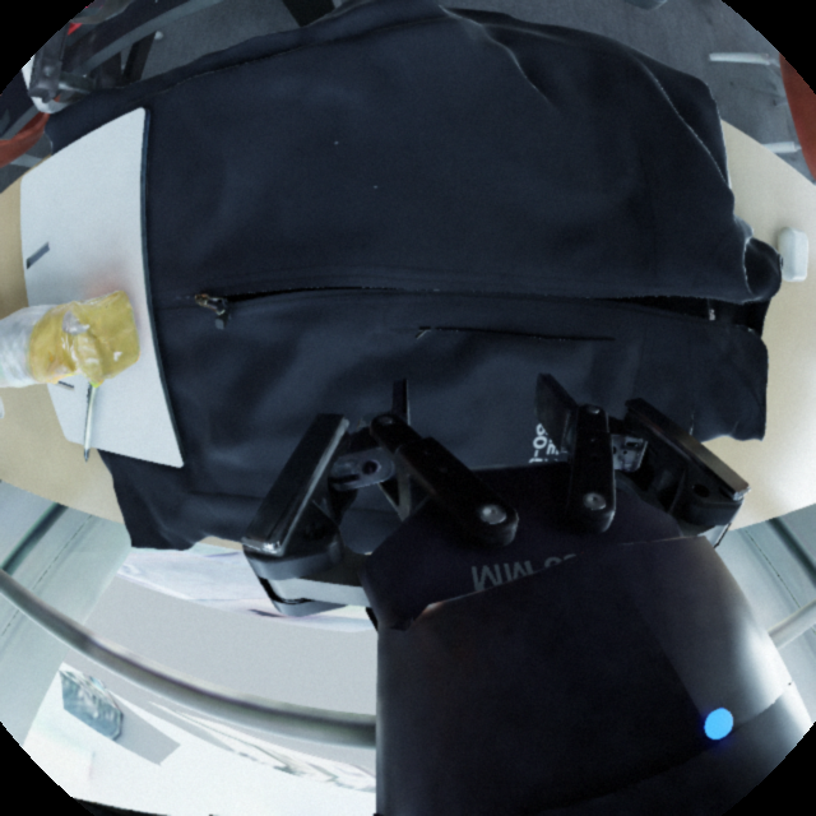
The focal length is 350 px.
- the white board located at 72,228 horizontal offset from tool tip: Left: 31.0 cm
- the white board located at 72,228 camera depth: 17.2 cm
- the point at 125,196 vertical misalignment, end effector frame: Up: 12.9 cm
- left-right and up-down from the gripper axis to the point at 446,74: Left: 0.9 cm; up: 17.4 cm
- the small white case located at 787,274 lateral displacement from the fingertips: Right: 31.5 cm
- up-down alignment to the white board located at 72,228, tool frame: Up: 12.4 cm
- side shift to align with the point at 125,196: Left: 23.4 cm
